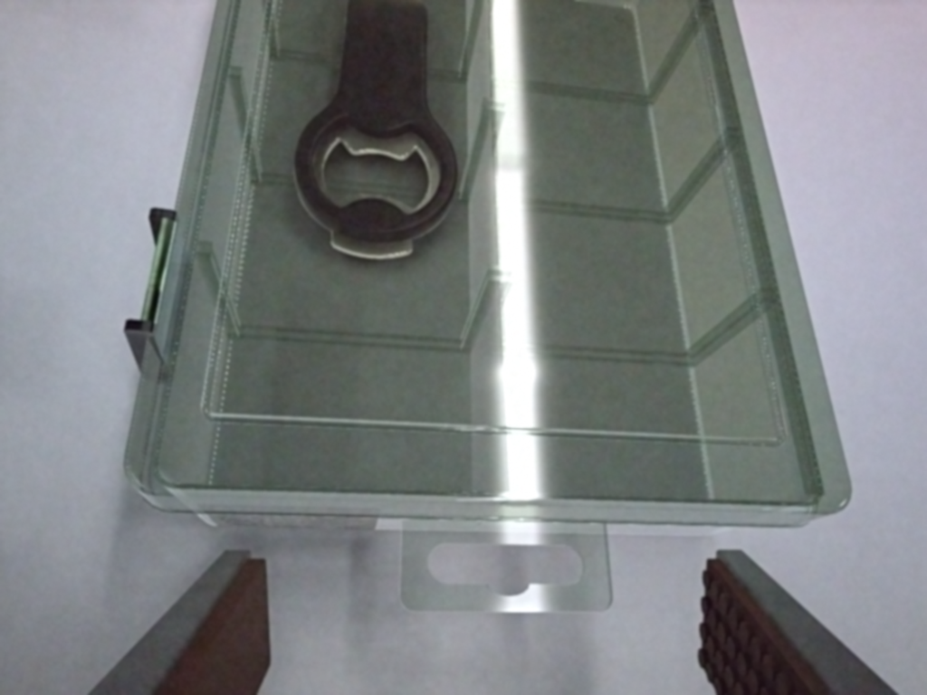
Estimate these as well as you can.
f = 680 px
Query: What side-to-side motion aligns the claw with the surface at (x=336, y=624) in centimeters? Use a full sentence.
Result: Lining my fingers up with the surface at (x=336, y=624) takes a sideways move of 3.2 centimeters left.
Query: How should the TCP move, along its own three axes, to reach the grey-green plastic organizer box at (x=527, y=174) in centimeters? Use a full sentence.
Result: Using the gripper's own axes, the move from the fingertips to the grey-green plastic organizer box is 1.1 centimeters right, 7.8 centimeters up and 3.5 centimeters forward.
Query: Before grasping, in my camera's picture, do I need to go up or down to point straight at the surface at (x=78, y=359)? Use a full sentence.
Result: Per the wrist feed, pointing the jaws at the surface at (x=78, y=359) needs a move up.
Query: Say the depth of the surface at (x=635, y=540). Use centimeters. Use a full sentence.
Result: The range from the camera to the surface at (x=635, y=540) is 17.0 centimeters.
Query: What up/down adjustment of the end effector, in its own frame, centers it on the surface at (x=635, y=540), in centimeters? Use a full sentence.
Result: In the gripper's frame, the vertical correction needed to align with the surface at (x=635, y=540) is 1.1 centimeters down.
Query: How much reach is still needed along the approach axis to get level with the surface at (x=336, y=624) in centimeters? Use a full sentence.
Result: The surface at (x=336, y=624) lies ahead of the gripper tips, along the gripper axis, by 1.8 centimeters.
